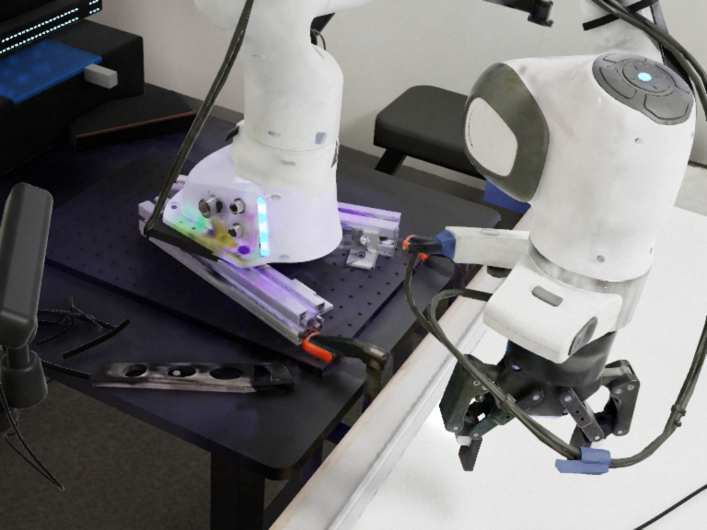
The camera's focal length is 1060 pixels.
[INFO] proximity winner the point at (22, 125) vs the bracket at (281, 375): The bracket at (281, 375)
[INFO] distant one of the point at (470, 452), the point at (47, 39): The point at (47, 39)
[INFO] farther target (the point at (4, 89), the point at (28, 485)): The point at (28, 485)
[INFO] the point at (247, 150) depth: 121 cm
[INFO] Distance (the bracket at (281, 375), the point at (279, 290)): 11 cm
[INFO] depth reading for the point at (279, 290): 122 cm
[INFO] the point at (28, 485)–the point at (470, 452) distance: 137 cm
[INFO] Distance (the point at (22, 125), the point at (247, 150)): 45 cm
